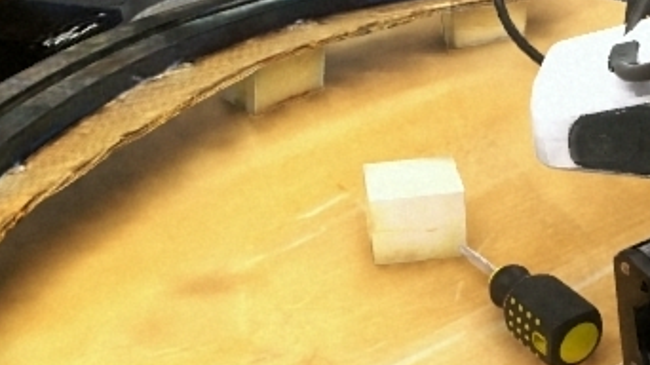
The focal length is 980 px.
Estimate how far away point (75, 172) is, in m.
0.583
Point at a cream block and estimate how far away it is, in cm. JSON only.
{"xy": [413, 194], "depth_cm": 53.6}
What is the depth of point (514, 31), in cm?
47.3
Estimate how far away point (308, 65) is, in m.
0.761
